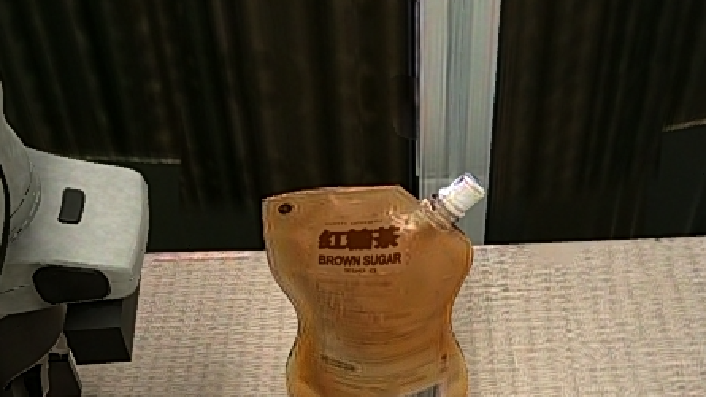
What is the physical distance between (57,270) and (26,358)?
71 mm

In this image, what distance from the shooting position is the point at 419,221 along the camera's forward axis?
0.51 meters

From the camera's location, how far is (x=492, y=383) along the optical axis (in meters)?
0.63

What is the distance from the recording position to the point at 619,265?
2.282 ft

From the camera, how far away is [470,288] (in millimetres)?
687

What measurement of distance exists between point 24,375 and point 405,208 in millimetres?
207

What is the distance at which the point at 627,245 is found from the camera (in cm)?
70.8

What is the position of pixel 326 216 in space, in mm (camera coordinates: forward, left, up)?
(503, 13, -9)

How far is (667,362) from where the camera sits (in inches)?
25.12

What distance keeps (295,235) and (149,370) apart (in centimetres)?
19.3

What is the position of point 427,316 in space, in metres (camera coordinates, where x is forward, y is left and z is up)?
(0.550, -0.040, -0.063)

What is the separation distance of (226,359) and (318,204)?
0.20 m

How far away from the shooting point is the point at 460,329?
0.66 m

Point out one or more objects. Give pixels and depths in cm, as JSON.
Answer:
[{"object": "brown spout pouch", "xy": [365, 308], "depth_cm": 53.1}]

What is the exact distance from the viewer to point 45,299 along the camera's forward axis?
0.43 m
